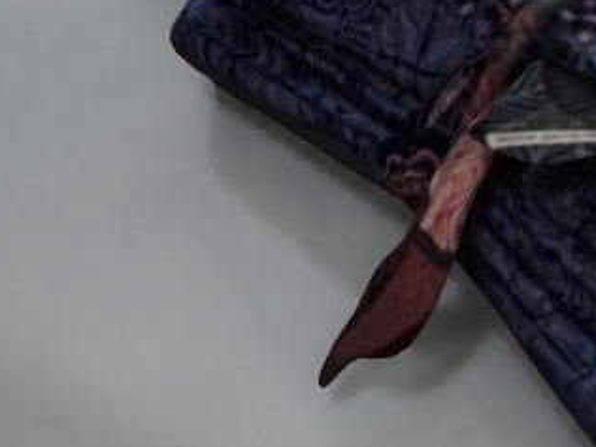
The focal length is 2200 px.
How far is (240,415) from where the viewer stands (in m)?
0.771

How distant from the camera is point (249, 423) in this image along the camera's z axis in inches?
30.23

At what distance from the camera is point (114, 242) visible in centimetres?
83.5

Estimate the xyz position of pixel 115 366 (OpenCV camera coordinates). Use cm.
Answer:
(-6.5, 5.2, 79.3)

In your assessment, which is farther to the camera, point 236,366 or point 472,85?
point 236,366

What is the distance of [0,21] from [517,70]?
28.7 cm

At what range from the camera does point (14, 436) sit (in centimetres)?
77.8

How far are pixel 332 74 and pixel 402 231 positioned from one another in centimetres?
7.7

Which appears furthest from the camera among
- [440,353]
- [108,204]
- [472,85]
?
[108,204]

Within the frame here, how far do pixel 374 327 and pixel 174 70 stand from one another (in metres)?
0.196

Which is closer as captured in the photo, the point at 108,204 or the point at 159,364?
the point at 159,364

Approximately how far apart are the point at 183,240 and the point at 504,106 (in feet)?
0.576

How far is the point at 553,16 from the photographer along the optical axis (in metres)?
0.736

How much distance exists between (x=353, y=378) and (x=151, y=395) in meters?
0.072

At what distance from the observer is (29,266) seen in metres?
0.832

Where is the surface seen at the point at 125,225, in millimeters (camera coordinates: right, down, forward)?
(-66, 1, 840)

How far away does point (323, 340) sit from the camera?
78.9 centimetres

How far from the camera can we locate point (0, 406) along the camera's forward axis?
788 millimetres

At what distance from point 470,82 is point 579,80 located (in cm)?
4.2

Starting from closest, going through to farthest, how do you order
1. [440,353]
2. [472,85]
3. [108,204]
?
[472,85] → [440,353] → [108,204]

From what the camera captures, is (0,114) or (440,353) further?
(0,114)

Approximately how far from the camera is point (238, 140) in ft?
2.831

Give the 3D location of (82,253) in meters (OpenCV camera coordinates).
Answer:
(-0.082, 0.011, 0.833)
